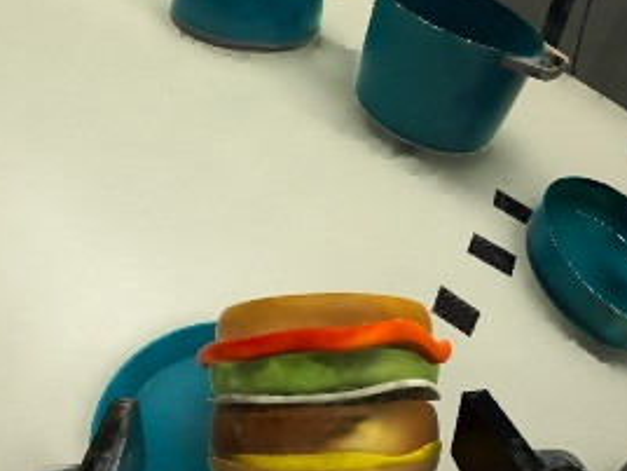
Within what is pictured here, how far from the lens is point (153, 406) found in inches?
6.80

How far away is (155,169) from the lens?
0.256 meters

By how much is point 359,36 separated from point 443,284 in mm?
256

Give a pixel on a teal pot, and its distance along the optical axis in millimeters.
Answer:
[422,66], 278 millimeters

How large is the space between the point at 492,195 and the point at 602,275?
0.275 ft

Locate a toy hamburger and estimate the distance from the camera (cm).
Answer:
(298, 455), 11.5 cm

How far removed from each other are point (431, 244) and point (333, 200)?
5.6 cm

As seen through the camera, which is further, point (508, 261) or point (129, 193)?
point (508, 261)

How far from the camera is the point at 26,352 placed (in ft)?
0.569

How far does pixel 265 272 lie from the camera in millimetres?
228

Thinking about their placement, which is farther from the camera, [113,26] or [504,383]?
[113,26]

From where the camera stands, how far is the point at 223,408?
5.23 inches

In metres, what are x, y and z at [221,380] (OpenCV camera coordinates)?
(-0.024, 0.039, 0.135)

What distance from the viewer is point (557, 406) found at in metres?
0.214

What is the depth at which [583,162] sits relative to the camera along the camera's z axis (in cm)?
36.6

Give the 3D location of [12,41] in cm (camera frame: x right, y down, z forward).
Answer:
(-21.5, -14.1, 31.2)

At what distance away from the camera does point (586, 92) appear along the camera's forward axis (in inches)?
18.38

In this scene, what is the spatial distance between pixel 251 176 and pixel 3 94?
0.544ft

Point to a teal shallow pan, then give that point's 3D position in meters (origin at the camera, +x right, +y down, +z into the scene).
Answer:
[595,249], at (0.176, 0.010, 0.292)

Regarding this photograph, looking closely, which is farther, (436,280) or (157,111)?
(157,111)
